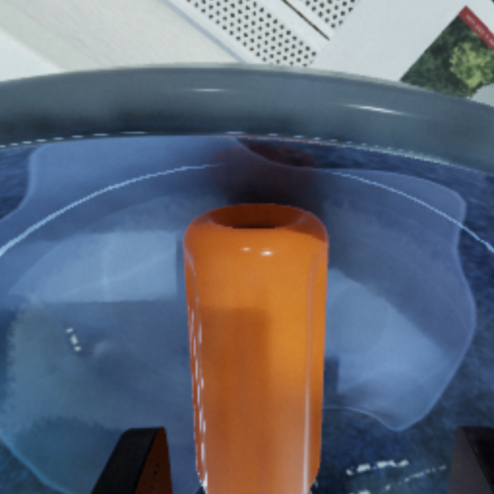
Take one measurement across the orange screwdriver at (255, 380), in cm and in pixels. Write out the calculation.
Actual span ≈ 2.9 cm
Edges: (191, 380), (323, 380)
Span in the image = 323 - 191 = 132 px
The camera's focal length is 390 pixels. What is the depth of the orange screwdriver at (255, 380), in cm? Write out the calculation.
Depth = focal length * actual span / span in the image = 390 * 2.9 / 132 = 8.6 cm
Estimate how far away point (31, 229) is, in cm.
8.6
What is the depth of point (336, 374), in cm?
13.7
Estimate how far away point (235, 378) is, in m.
0.07
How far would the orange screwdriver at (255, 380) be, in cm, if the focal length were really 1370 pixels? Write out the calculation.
Depth = focal length * actual span / span in the image = 1370 * 2.9 / 132 = 30.1 cm
